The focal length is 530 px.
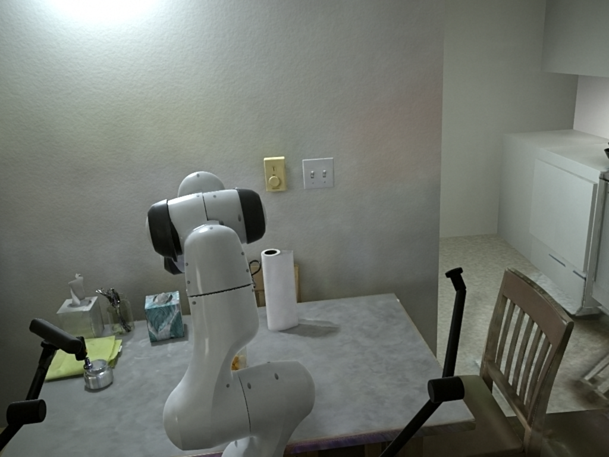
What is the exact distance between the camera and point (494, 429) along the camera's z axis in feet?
5.720

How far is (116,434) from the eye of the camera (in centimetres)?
137.9

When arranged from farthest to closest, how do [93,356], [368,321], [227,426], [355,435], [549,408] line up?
[549,408] > [368,321] > [93,356] > [355,435] > [227,426]

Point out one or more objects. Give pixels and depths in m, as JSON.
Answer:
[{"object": "white paper towel roll", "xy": [276, 279], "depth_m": 1.774}, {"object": "clear glass jar", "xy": [121, 324], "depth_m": 1.840}, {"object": "teal tissue box", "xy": [160, 327], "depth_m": 1.804}, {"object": "silver round jar", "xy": [101, 378], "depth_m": 1.568}, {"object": "chair", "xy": [477, 441], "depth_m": 1.697}]

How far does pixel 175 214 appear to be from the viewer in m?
0.922

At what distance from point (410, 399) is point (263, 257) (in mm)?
643

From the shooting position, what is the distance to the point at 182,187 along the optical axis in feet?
3.371

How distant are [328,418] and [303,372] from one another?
1.855 feet

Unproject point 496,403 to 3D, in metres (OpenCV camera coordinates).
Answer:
(0.676, 0.618, 1.864)

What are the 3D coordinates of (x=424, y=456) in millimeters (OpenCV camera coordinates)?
(374, 711, 1648)

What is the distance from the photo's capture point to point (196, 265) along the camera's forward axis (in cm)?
84.9

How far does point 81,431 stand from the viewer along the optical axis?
1400 millimetres

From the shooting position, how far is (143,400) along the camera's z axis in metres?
1.510

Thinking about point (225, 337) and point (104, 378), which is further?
point (104, 378)

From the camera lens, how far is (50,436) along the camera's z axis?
1.388 metres

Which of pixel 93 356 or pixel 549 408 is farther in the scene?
pixel 549 408

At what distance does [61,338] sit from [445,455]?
119.3 centimetres

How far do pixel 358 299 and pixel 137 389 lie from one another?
2.825ft
